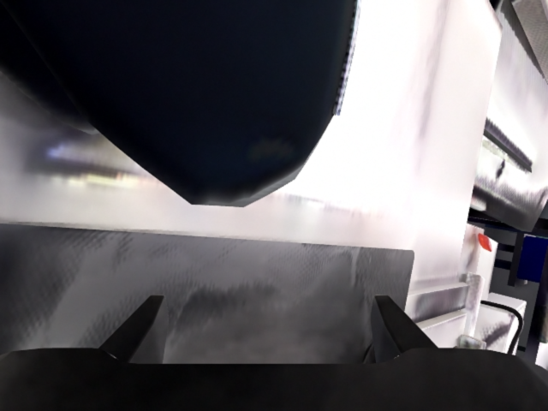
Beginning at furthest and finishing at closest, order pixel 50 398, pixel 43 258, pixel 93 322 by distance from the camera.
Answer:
pixel 93 322
pixel 43 258
pixel 50 398

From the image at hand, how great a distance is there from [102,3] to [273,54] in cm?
6.6

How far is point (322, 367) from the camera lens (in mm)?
30

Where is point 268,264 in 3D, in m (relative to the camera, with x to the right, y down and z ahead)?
(-0.004, 0.042, 0.347)

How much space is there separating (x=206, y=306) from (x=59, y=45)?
0.672ft

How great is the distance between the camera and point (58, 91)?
213mm

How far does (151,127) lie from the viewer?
15.0cm

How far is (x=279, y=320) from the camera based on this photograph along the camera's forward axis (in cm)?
37.0

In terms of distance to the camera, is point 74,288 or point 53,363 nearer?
point 53,363

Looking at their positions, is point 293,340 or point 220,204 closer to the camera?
point 220,204

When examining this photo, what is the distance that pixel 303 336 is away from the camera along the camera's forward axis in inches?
15.84

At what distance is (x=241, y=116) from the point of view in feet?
0.57

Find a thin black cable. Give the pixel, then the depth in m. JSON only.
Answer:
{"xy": [509, 352], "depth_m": 0.854}

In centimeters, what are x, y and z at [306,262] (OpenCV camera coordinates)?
(2.6, 4.5, 38.8)

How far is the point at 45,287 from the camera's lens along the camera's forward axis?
0.22 meters

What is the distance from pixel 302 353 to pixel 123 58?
32.2 cm

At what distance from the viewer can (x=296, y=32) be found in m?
0.18

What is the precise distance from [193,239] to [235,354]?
0.10 m
